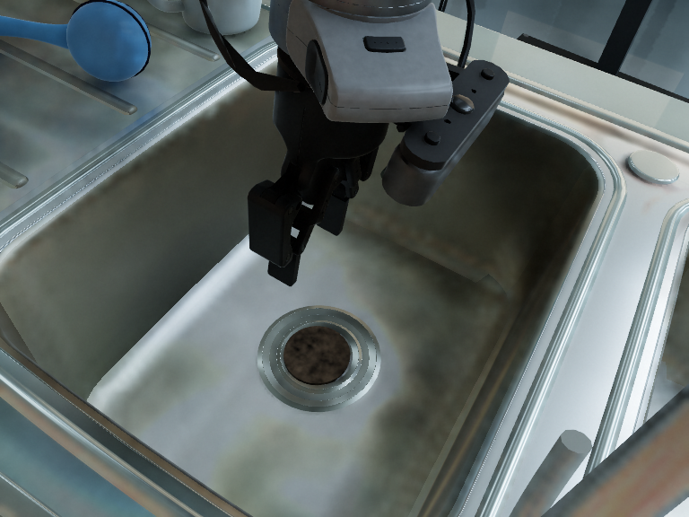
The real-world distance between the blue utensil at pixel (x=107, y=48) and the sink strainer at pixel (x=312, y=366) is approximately 293 mm.
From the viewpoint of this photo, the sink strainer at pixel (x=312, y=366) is 533 mm away.
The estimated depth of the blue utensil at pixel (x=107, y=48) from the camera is 456 mm.
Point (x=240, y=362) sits 532 mm from the camera.
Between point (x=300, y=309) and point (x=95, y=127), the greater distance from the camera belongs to point (x=300, y=309).
